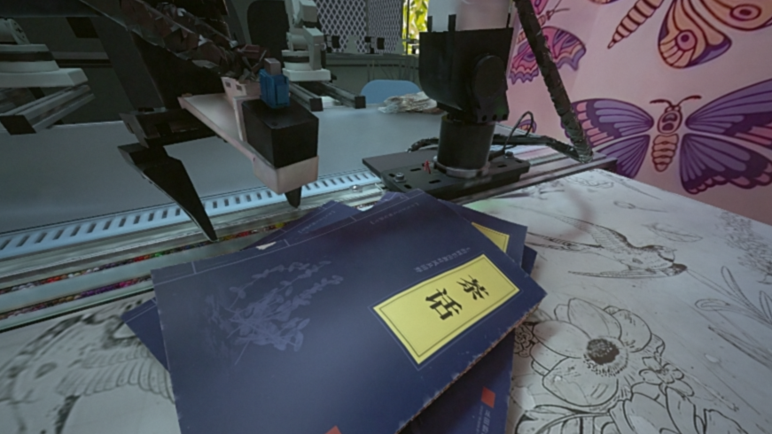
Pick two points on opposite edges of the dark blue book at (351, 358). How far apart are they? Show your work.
Actual size ≈ 18.0 cm
Endpoints: (176, 411), (542, 301)
Apparent size = √((542 − 176)² + (411 − 301)²) = 382 px
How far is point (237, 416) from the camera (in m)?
0.09
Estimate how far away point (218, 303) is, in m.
0.13
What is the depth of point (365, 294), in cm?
13.2
